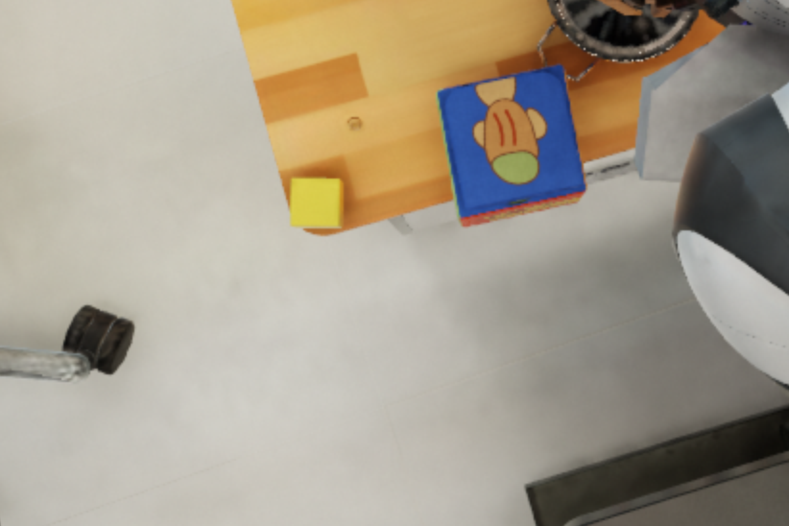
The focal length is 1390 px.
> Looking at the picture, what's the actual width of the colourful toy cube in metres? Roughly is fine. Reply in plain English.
0.08 m wide.
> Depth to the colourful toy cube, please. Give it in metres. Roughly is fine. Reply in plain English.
Looks like 0.80 m.
